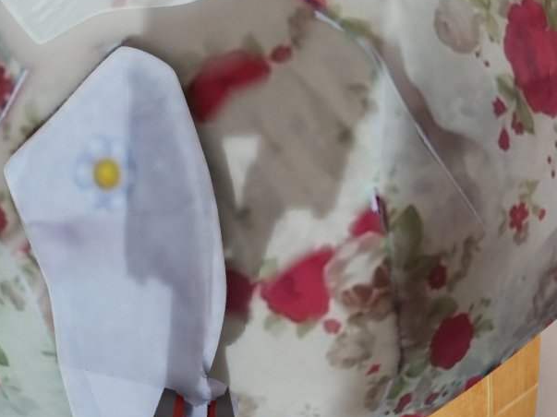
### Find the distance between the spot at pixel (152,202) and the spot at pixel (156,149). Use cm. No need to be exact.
Roughly 2 centimetres

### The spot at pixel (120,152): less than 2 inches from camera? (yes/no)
No

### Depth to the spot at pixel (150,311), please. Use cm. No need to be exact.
Roughly 13 centimetres

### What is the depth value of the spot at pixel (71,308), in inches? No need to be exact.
Roughly 5 inches

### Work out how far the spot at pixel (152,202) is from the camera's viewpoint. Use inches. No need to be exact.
Roughly 5 inches

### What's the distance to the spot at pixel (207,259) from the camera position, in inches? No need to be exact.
Roughly 5 inches

